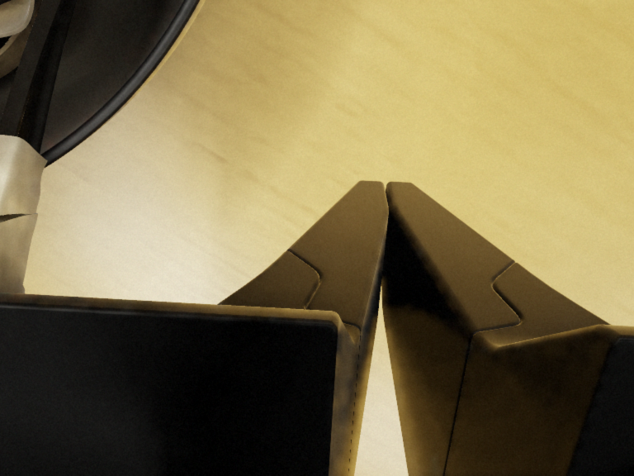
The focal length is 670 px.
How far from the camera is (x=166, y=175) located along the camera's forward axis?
0.197 metres

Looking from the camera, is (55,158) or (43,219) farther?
(43,219)

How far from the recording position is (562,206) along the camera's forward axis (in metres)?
0.199

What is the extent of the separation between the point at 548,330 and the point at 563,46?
0.481 feet

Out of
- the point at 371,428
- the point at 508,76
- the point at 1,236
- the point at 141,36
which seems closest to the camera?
the point at 1,236

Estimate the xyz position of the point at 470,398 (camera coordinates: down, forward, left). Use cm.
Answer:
(1.5, 6.3, -1.4)

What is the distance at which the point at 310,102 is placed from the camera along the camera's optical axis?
191mm

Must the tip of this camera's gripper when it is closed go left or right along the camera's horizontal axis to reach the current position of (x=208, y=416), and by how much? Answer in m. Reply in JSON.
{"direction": "left", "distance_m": 0.018}

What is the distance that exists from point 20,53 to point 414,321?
0.443 feet

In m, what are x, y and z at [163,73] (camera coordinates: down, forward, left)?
(-0.046, 0.189, 0.043)

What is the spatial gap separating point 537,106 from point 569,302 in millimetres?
136

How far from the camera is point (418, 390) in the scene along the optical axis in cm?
8.2

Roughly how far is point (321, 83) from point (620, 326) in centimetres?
15.9

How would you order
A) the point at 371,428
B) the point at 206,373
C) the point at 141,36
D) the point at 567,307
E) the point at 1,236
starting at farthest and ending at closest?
the point at 371,428, the point at 141,36, the point at 1,236, the point at 567,307, the point at 206,373

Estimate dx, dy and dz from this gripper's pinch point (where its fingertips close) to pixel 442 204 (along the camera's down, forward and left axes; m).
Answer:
(-0.006, 0.086, -0.026)

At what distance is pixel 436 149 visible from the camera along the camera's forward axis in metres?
0.195

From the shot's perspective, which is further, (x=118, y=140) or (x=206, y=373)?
(x=118, y=140)

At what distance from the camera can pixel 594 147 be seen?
0.195 meters

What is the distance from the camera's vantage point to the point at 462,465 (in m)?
0.065

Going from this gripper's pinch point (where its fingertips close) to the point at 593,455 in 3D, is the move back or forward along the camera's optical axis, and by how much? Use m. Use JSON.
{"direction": "back", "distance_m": 0.071}

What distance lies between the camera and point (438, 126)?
0.633 feet

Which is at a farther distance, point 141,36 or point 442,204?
point 442,204

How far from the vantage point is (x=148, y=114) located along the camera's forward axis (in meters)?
0.192

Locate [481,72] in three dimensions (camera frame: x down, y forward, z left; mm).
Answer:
(-46, 189, -46)

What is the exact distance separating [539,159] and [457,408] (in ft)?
0.471

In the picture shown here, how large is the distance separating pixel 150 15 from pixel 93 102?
2.6 cm

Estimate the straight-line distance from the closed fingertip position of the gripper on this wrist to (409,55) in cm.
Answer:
8.9
